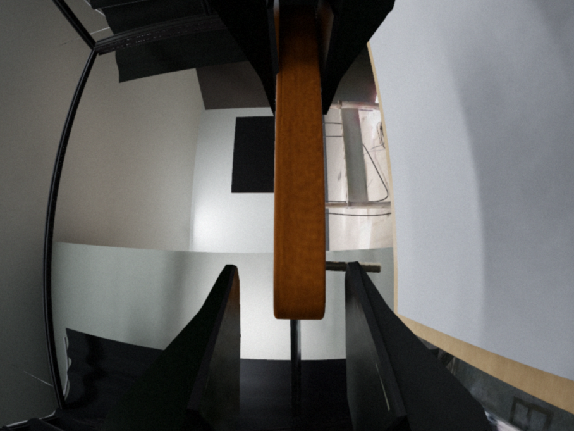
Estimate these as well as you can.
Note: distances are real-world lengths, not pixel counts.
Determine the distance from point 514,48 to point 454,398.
approximately 221 millimetres
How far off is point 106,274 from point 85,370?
approximately 668 millimetres
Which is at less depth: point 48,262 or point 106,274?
point 48,262
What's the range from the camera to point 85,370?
approximately 1120 millimetres
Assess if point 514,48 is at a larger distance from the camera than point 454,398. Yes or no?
yes
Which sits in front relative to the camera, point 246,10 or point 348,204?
point 246,10
